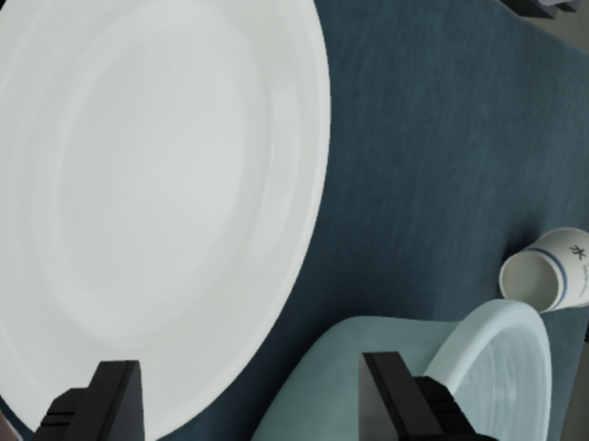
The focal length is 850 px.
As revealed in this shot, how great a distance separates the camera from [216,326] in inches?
14.45

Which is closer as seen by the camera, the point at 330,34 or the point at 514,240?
the point at 330,34

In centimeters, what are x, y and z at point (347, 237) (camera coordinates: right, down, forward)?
(3.0, 0.9, 48.1)

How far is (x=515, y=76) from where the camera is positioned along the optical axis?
0.660 m

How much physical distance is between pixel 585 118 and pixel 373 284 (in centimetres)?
44.2

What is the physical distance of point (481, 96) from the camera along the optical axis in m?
0.608

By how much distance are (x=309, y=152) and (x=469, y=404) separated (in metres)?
0.258

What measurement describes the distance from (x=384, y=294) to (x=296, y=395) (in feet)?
0.417

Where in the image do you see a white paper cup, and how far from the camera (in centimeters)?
(574, 259), 72.9 centimeters

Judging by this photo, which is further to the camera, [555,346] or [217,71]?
[555,346]

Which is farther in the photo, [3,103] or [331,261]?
[331,261]

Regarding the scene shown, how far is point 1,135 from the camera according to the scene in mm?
243

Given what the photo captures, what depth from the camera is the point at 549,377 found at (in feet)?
1.761

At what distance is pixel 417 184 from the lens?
1.797 feet

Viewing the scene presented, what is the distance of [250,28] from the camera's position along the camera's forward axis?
13.69 inches

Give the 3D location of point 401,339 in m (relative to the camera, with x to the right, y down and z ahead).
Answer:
(0.056, 0.063, 0.447)

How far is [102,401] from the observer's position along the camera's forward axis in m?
0.133

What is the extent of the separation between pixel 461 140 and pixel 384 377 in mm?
472
